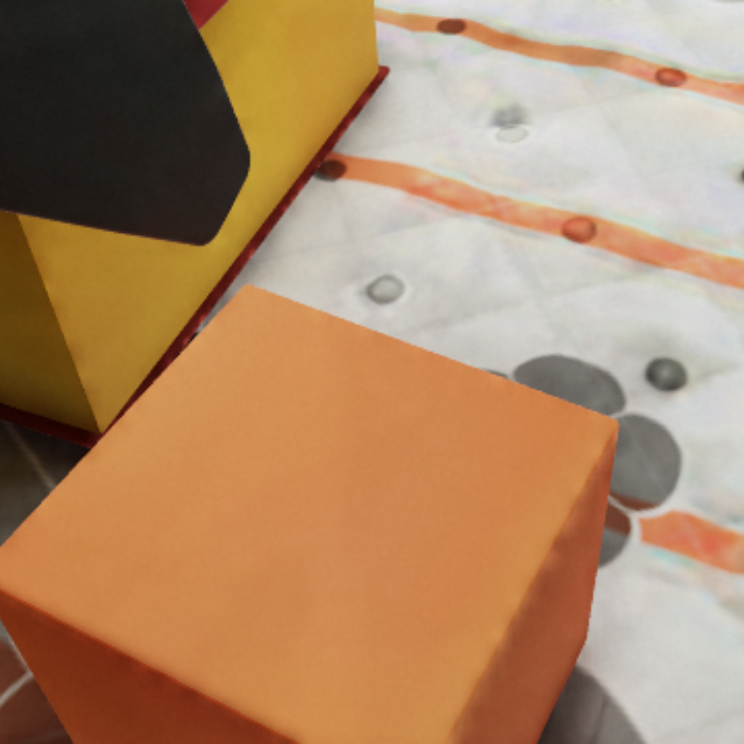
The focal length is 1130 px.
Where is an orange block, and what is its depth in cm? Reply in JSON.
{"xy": [275, 571], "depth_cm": 13.1}
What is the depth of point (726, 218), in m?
0.26
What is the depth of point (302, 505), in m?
0.14
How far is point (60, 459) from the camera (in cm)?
21.8
